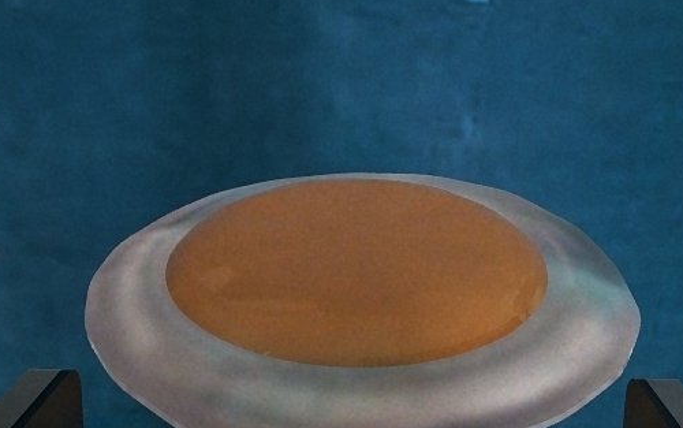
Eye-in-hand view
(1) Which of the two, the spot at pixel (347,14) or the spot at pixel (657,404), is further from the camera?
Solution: The spot at pixel (347,14).
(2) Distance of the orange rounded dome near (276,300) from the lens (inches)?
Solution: ~5.4 inches.
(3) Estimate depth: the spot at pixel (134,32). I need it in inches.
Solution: ~13.6 inches.
